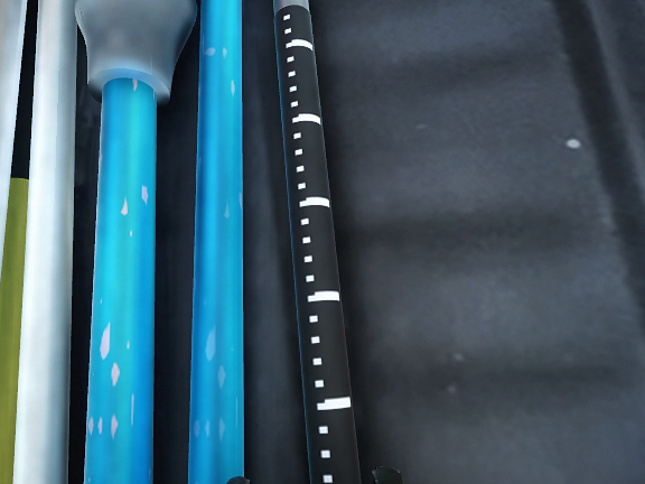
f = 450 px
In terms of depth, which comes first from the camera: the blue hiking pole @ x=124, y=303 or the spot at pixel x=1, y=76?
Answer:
blue hiking pole @ x=124, y=303
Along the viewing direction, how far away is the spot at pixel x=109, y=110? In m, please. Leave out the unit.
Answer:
0.135
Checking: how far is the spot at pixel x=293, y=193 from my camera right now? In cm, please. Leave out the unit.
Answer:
13.5
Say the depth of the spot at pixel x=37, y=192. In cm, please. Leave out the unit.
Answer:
14.2
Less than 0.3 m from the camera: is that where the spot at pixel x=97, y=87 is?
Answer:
yes
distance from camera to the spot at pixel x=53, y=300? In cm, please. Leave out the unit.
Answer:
13.4
